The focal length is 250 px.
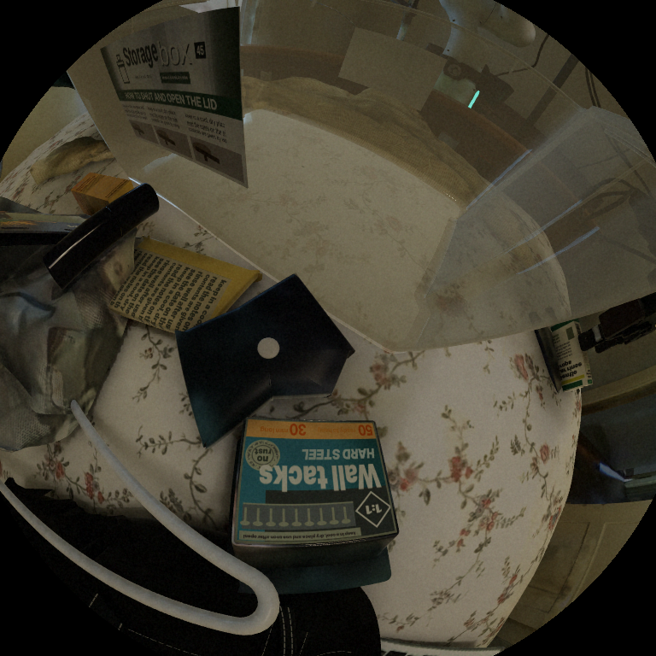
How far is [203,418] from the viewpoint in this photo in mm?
131

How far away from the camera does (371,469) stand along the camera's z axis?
0.130 m

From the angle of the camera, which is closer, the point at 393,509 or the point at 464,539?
the point at 393,509

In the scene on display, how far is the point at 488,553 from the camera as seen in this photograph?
0.469 feet

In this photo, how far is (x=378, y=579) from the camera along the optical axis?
9.7 cm

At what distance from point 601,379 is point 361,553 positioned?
6.650 ft

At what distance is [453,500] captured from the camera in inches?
6.51

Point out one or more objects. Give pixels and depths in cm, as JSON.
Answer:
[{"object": "dark pouch", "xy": [289, 336], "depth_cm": 16.0}, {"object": "beige cloth", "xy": [100, 153], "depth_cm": 24.2}, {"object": "glossy black cylinder", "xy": [92, 241], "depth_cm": 12.8}, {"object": "white hanger", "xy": [131, 483], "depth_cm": 8.4}, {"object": "yellow packet", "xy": [159, 286], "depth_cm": 17.7}, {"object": "teal package", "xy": [286, 513], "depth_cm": 10.1}]

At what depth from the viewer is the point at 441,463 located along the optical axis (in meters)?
0.180

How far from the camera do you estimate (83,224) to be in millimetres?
121

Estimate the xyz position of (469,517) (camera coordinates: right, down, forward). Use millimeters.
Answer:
(129, 172, 160)

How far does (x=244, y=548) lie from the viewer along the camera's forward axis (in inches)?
3.27

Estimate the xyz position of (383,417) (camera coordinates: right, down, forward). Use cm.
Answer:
(4.5, 7.3, 19.5)

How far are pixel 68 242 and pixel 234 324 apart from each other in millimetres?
156

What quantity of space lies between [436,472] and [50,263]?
0.349 m

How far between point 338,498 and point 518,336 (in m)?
0.287

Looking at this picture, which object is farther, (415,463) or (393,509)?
(415,463)

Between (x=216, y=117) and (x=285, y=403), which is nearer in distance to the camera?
(x=216, y=117)
